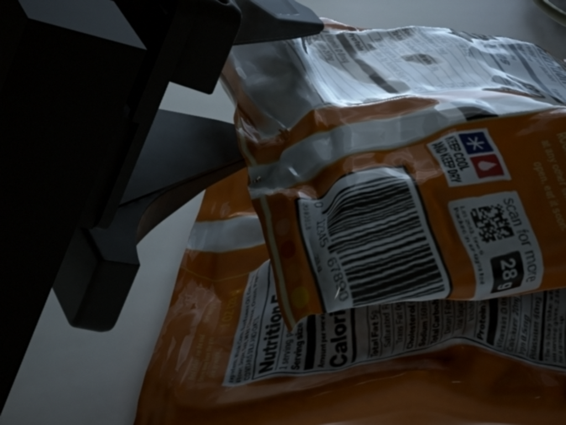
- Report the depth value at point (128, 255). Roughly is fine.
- 45 cm
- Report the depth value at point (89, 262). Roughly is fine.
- 45 cm
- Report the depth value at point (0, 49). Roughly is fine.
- 37 cm
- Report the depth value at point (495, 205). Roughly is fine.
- 48 cm
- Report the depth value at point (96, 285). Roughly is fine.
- 45 cm
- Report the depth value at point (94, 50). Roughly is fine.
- 37 cm
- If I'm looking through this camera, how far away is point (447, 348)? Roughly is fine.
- 51 cm
